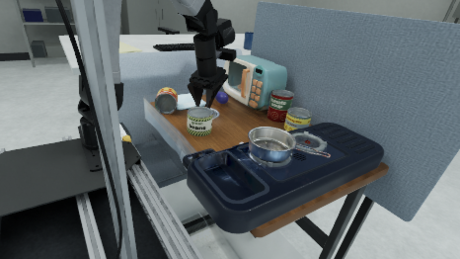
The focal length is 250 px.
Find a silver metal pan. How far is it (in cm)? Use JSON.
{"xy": [261, 136], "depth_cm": 56.4}
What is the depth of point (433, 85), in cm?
51.6
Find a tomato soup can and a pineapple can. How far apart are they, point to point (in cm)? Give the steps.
Tomato soup can: at (276, 104), depth ~ 75.0 cm
Pineapple can: at (298, 124), depth ~ 69.8 cm
Offset across the image ~ 7.8 cm
Depth offset = 75.0 - 69.8 = 5.2 cm
Straight-line distance = sqrt(offset across the image**2 + depth offset**2) = sqrt(7.8**2 + 5.2**2) = 9.4 cm
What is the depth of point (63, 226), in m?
0.443
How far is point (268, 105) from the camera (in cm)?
80.8
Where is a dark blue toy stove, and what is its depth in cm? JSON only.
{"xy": [258, 198], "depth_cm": 41.8}
